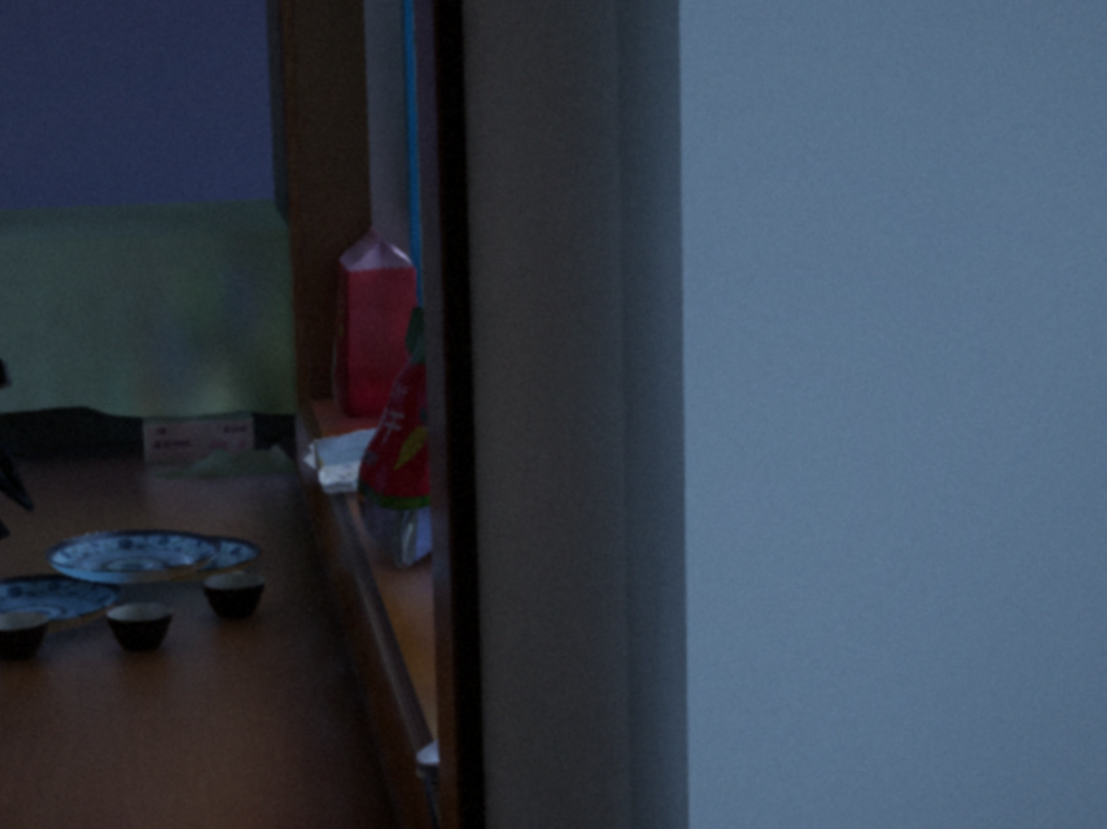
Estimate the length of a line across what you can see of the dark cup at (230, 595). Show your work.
Physical size: about 5.3 cm
Endpoints: (207, 599), (262, 592)
Size in pixels = sqrt((262 - 207)^2 + (599 - 592)^2) = 55 px
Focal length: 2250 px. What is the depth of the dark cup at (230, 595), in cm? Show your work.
Depth = focal length * physical size / size in pixels = 2250 * 5.3 / 55 = 216.8 cm
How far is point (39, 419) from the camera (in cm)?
294.3
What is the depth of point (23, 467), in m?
2.903
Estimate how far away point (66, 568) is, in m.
2.232
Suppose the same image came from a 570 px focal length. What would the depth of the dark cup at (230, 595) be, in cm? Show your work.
Depth = focal length * physical size / size in pixels = 570 * 5.3 / 55 = 54.9 cm
